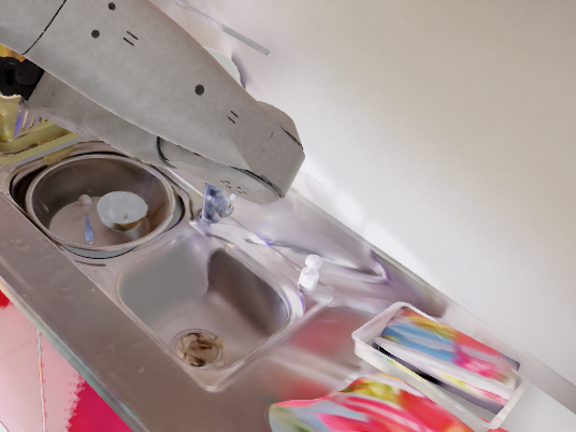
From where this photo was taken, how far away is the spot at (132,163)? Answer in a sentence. That's 5.2 feet.
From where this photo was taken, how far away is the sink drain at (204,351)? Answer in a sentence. That's 4.6 feet.
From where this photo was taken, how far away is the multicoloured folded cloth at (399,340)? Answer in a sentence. That's 4.0 feet.
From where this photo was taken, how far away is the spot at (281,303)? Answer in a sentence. That's 4.5 feet.
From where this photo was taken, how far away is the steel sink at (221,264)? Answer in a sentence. That's 4.8 feet.
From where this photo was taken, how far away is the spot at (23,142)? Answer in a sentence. That's 5.1 feet.
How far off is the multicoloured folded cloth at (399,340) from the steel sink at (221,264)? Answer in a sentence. I get 1.4 feet.
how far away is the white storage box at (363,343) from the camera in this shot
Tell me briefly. Estimated at 3.9 feet.
